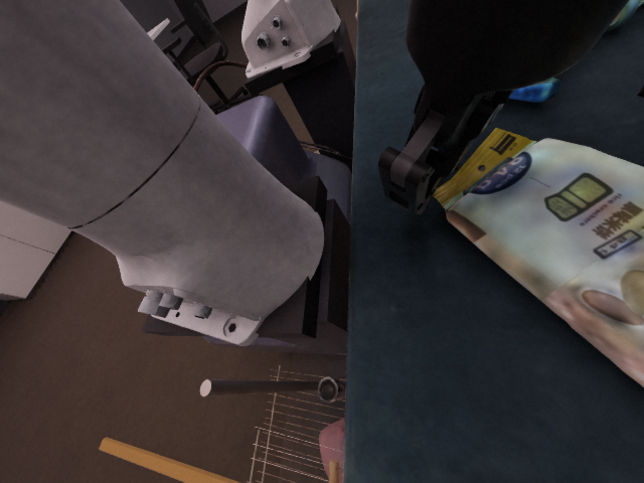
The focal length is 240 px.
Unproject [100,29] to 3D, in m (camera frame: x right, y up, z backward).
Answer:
(-0.085, 0.081, -0.092)

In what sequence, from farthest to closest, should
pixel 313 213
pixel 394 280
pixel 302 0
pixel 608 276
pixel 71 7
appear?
pixel 302 0
pixel 313 213
pixel 394 280
pixel 608 276
pixel 71 7

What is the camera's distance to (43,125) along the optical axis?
0.086 metres

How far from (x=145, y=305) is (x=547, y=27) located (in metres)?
0.280

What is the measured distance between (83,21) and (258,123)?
336 mm

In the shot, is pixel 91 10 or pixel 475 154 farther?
pixel 475 154

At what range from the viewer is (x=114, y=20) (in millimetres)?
97

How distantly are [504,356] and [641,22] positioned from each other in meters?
0.348

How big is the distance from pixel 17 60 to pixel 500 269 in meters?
0.264

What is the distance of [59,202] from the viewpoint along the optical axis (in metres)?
0.105

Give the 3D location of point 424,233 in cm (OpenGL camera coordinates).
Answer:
(9.2, 0.7, -21.5)

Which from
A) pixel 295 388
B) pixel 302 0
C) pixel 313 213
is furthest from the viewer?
pixel 295 388

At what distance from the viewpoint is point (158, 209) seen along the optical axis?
124 mm

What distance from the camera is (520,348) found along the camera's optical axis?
15.2cm

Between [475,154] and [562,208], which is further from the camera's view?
[475,154]

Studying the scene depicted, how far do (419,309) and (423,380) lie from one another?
0.049 metres

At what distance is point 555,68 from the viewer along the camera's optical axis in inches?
3.48

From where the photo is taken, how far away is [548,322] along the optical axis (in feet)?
0.501

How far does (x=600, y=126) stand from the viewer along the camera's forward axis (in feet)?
0.649

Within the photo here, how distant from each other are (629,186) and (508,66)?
12.7cm

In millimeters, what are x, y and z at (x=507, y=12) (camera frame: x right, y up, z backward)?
(57, 71, -74)

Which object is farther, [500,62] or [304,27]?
[304,27]

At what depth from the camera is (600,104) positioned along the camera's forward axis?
8.14 inches
